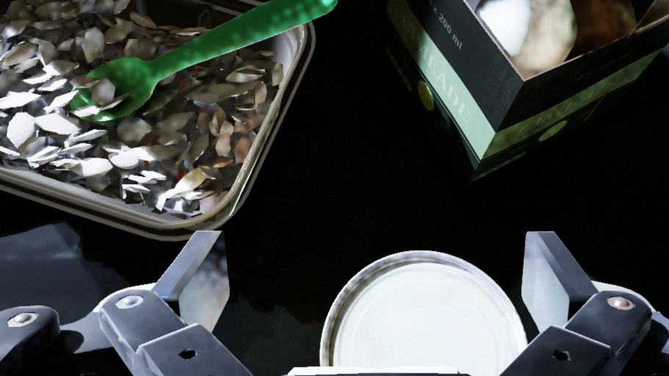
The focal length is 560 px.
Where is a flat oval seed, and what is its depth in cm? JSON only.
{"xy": [114, 37], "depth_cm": 30.6}
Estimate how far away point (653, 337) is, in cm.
11.2
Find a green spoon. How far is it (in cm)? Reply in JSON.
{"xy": [240, 29], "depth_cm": 28.3}
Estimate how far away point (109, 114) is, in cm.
28.6
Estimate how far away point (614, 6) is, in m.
0.241
